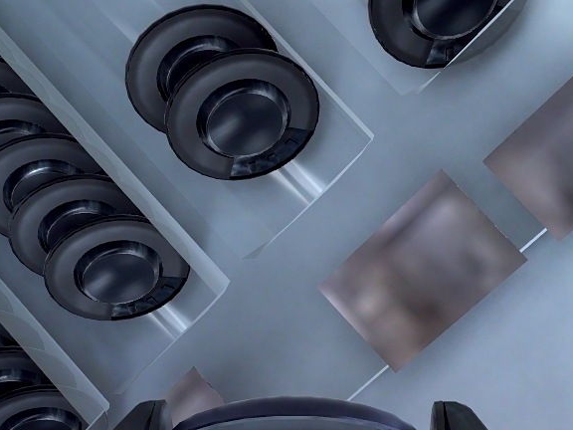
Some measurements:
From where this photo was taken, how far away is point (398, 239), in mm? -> It's about 161 millimeters away.
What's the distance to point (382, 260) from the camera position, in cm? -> Depth: 16.3 centimeters.
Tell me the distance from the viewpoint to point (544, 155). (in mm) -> The camera is 149 millimeters from point (544, 155).
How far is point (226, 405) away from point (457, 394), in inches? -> Best guess: 4.4 inches.
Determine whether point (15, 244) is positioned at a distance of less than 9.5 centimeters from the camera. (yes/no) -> no
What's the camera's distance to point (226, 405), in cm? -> Depth: 9.1 centimeters.
